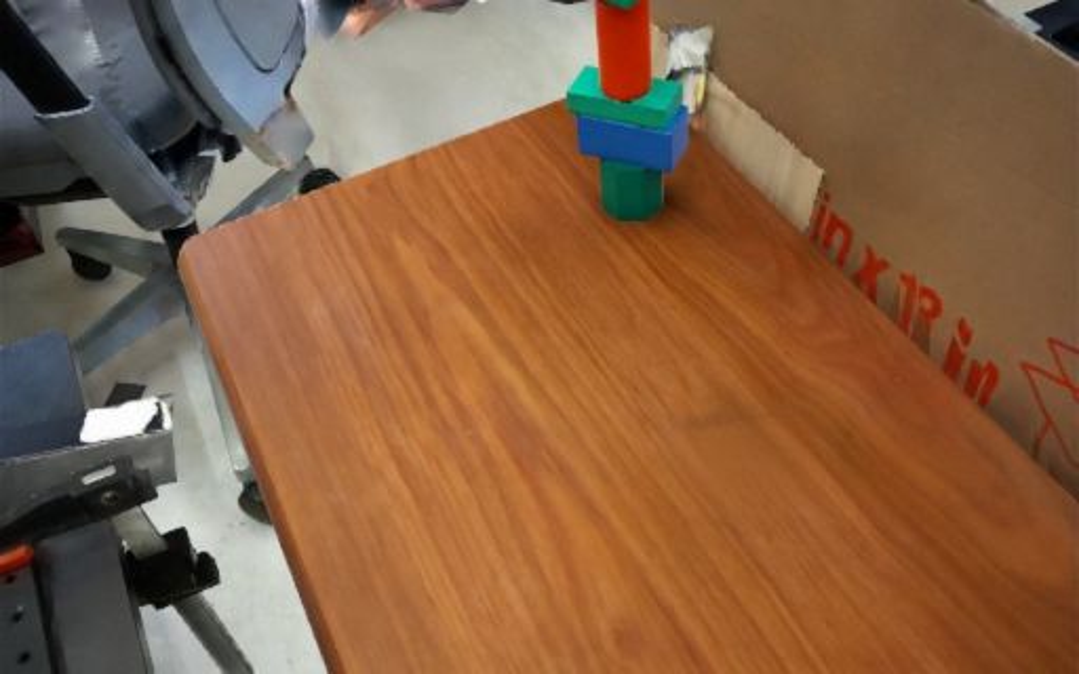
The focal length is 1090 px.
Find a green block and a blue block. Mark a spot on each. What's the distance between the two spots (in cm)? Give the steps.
Green block: pixel (624, 188), depth ≈ 65.1 cm
Blue block: pixel (664, 148), depth ≈ 62.3 cm
Difference in the image plane ≈ 2.8 cm
Depth difference = 65.1 − 62.3 = 2.8 cm
Total distance = √(difference in the image plane² + depth difference²) = √(2.8² + 2.8²) = 4.0 cm
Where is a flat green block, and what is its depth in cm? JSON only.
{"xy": [637, 110], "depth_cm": 61.3}
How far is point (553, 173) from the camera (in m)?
0.710
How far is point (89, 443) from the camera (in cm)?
62.3
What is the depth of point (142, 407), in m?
0.643
